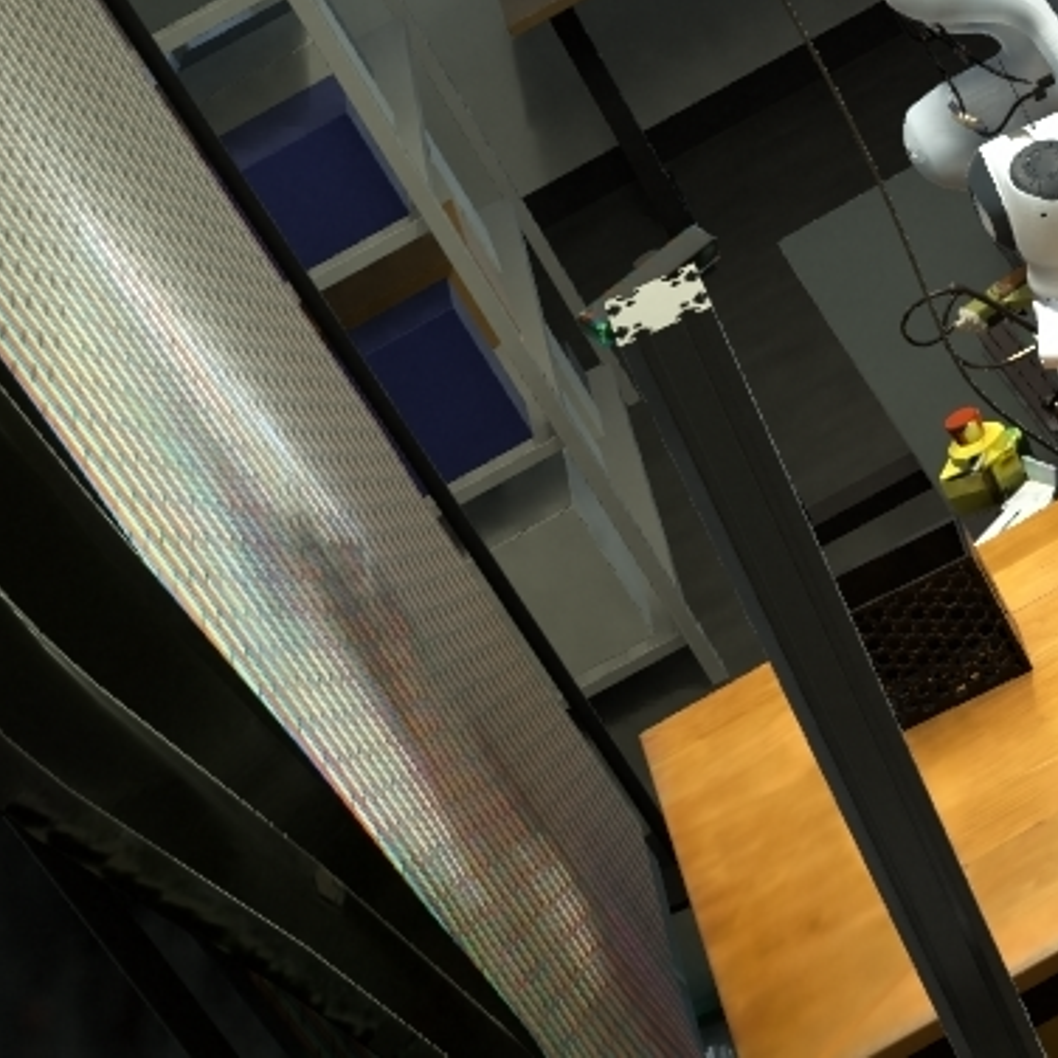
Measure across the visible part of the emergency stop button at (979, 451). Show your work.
Physical span ≈ 11.0 cm
Edges: (959, 411), (1004, 500)
Span in the image = √((1004 - 959)² + (500 - 411)²) = 100 px
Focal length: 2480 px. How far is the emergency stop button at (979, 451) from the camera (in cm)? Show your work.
Distance = focal length × physical span / span in the image = 2480 × 11.0 / 100 = 272.8 cm
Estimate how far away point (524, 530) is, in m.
4.030
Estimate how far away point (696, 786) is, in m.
2.304
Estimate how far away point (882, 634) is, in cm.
217.4
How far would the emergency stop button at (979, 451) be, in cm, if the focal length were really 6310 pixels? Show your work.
Distance = focal length × physical span / span in the image = 6310 × 11.0 / 100 = 694.1 cm
